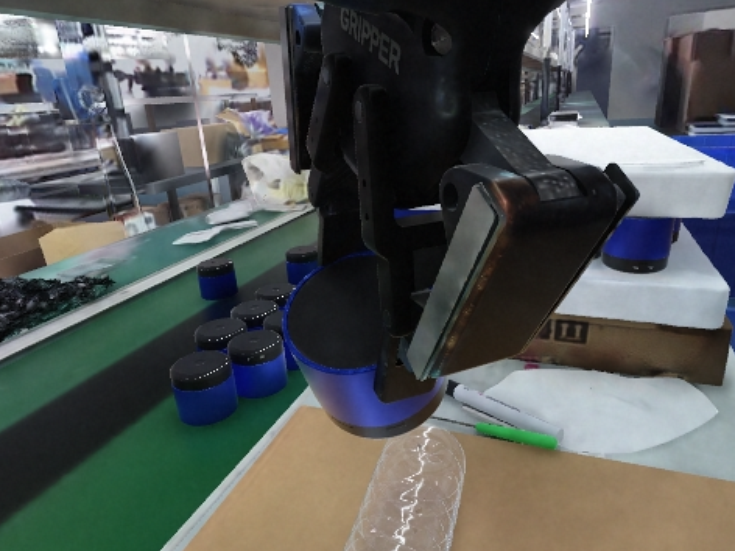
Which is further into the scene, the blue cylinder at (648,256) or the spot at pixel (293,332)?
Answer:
The blue cylinder at (648,256).
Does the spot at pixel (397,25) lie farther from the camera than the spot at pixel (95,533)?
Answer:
No.
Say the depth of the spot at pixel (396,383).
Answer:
17.3 centimeters.
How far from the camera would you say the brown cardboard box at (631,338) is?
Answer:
50.5 centimeters.
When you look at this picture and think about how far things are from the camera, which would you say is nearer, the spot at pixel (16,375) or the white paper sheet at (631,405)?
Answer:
The white paper sheet at (631,405).
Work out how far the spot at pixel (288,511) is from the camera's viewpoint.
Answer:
36.8 centimeters.
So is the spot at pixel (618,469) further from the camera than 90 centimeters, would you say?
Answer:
No.
